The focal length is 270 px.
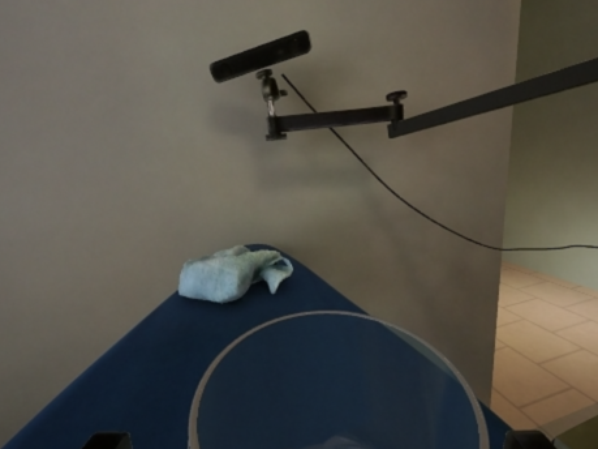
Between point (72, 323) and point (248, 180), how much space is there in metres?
0.46

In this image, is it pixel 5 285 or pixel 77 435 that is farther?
pixel 5 285

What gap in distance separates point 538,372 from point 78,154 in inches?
74.66

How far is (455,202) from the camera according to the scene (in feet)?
2.37

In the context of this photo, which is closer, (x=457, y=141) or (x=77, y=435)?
(x=77, y=435)

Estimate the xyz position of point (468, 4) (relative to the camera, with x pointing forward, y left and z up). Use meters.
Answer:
(0.640, -0.391, 0.497)

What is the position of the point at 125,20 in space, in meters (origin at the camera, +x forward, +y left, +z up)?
(0.513, 0.298, 0.350)

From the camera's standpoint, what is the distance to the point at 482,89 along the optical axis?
68.4 cm

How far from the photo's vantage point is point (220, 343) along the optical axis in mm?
263

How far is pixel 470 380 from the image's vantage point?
0.85 m

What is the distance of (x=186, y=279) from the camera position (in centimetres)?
34.9

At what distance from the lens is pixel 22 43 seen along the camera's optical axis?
48.9 centimetres

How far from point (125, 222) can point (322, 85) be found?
0.49 m

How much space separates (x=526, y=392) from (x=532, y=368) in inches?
7.07

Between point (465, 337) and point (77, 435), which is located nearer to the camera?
point (77, 435)

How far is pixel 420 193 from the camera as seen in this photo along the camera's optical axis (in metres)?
0.69

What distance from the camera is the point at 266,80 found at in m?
0.47
